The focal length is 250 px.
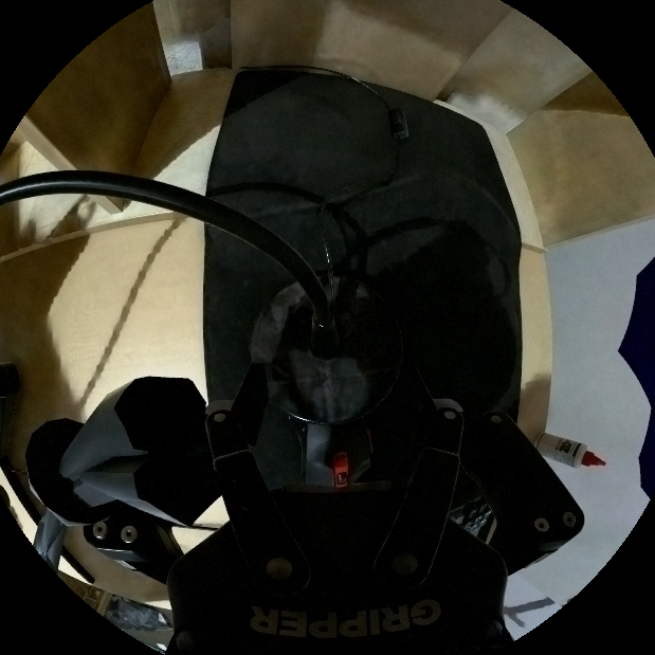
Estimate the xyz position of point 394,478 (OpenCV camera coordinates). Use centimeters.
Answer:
(7.5, 17.0, 24.3)

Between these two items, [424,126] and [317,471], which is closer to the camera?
[317,471]

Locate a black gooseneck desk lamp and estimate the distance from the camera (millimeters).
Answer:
[297, 334], 191 millimeters

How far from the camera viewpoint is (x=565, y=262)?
485 millimetres

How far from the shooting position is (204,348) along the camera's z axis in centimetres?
20.7

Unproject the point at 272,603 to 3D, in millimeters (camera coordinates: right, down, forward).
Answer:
(-11, 57, 29)

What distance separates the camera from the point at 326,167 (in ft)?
0.696

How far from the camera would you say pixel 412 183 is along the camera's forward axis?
0.234 m

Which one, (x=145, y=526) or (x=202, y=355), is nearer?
(x=145, y=526)

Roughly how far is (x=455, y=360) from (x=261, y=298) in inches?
8.58

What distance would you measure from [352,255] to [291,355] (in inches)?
4.50

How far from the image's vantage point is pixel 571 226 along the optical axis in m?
0.236

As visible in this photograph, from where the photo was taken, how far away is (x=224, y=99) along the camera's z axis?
197 millimetres

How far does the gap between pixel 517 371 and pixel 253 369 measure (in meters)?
0.358

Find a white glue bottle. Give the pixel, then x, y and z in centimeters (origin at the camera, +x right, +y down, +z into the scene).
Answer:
[571,452], at (38.4, 19.8, 22.9)

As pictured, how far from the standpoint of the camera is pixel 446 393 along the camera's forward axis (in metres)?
0.259

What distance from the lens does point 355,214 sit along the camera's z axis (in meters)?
0.223

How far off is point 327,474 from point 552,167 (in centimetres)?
54.0

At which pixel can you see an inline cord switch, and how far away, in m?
[395,130], 0.232 m

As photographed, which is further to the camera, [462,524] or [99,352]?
[462,524]
